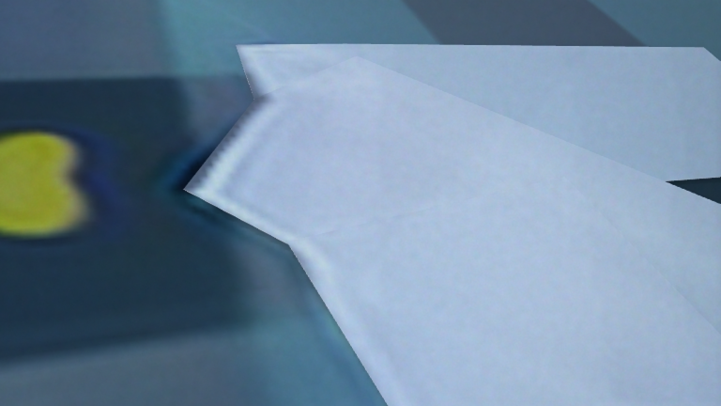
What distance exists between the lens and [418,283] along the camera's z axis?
7.20 inches

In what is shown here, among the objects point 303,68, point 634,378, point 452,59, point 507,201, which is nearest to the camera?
point 634,378

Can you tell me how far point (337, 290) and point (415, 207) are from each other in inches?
1.65

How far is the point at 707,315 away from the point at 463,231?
0.066 m

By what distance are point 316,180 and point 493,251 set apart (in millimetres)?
51

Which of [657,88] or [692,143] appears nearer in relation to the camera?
[692,143]

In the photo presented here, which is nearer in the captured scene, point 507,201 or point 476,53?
point 507,201

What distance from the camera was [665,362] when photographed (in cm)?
17.8

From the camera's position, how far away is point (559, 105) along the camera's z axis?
0.271m

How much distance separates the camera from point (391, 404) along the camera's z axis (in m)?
0.154

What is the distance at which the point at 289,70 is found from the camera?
0.833 ft

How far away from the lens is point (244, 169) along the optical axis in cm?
20.5

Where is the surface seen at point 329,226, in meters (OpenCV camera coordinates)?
(-0.008, 0.006, 0.193)

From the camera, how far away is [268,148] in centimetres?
21.5

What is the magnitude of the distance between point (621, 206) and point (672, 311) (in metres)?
0.043

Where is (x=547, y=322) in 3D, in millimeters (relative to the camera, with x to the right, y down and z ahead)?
(45, 29, 181)

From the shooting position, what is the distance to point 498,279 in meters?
0.189
